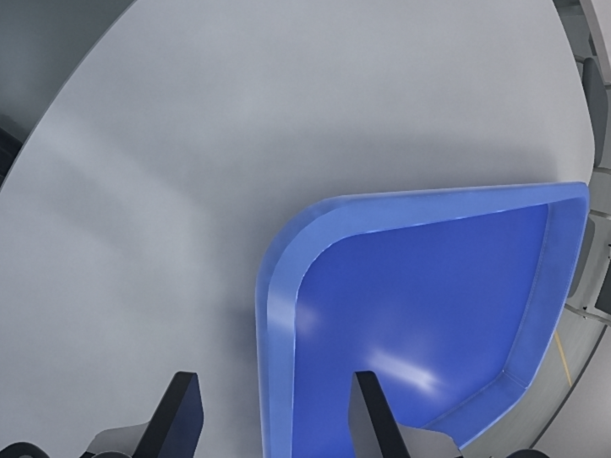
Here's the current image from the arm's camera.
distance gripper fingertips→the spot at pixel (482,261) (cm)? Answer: 22.2
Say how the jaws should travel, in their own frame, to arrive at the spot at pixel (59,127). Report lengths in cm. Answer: left by 9.1, up by 8.9, forward by 3.1
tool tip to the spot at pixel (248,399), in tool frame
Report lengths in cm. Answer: left by 2.0, down by 7.0, forward by 8.1
